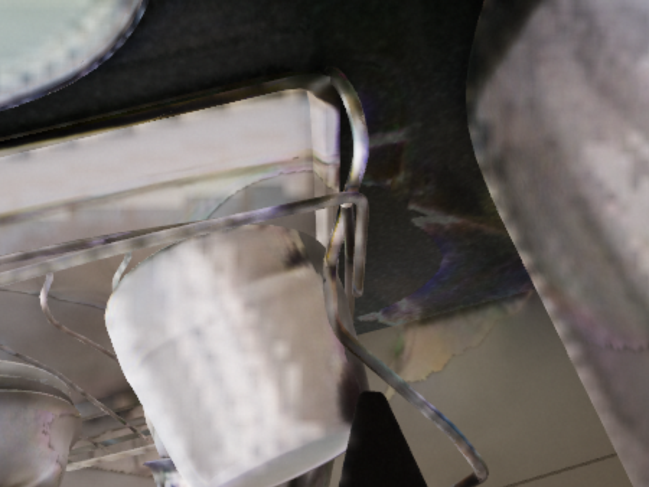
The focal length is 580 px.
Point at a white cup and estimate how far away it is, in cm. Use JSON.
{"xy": [238, 422], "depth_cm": 23.2}
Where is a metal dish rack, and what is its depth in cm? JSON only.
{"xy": [101, 248], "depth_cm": 22.5}
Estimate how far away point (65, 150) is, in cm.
25.3
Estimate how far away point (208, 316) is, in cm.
23.9
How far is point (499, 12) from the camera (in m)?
0.212
